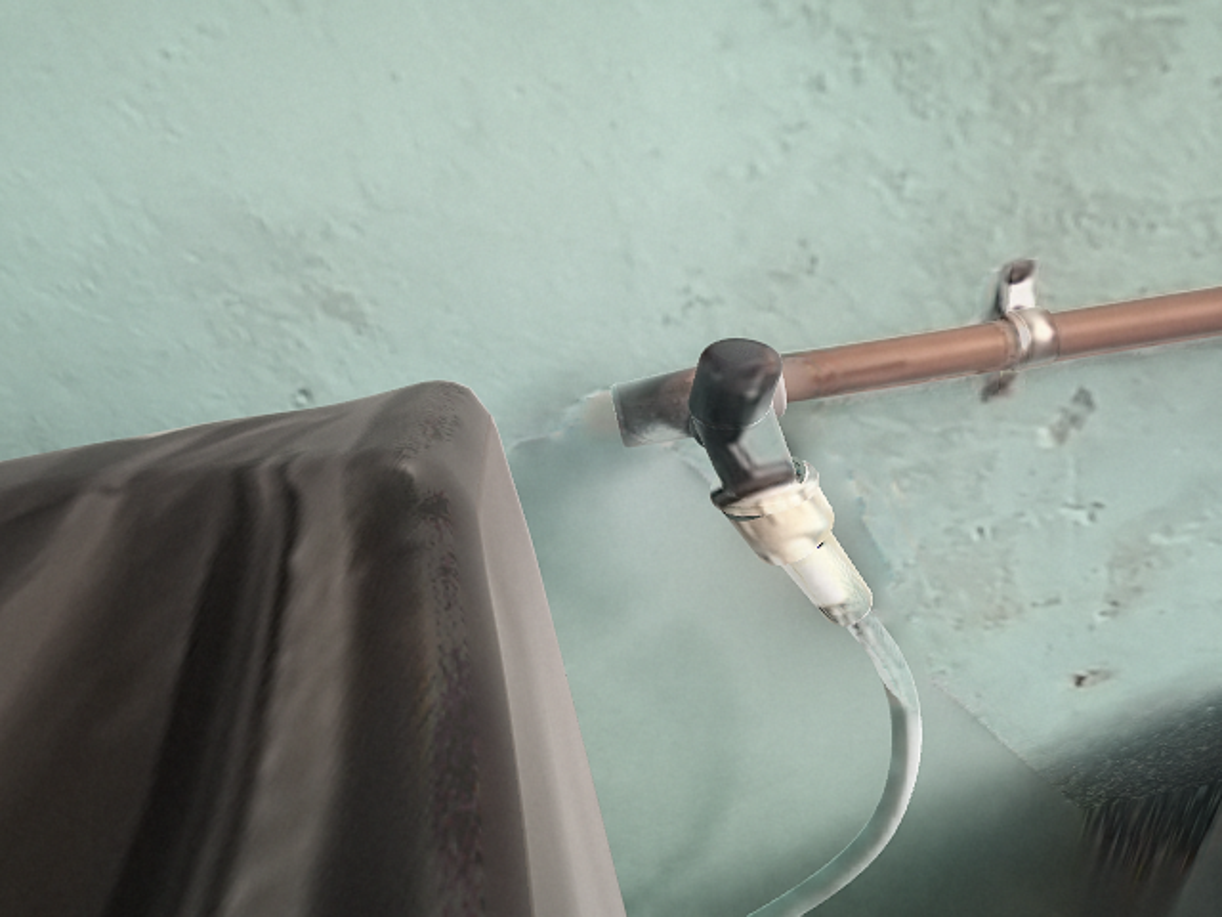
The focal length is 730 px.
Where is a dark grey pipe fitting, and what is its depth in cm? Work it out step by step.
Pixel: (749, 469)
Edges: (718, 340), (773, 513)
Span in pixels = sqrt((773 - 718)^2 + (513 - 340)^2) = 182 px
Physical span: about 6.5 cm
Distance = focal length * physical span / span in pixels = 730 * 6.5 / 182 = 26.1 cm
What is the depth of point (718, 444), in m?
0.257
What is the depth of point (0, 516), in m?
0.152
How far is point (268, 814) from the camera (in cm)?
9.8
